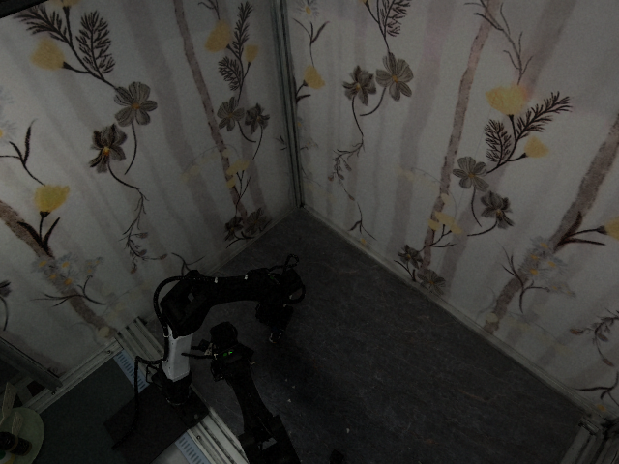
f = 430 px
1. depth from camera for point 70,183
Maybe 98.9 cm.
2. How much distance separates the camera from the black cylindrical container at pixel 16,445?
Somewhere near 110.5 cm.
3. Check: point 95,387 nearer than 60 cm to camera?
no
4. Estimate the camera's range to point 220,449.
Estimated at 115.1 cm.
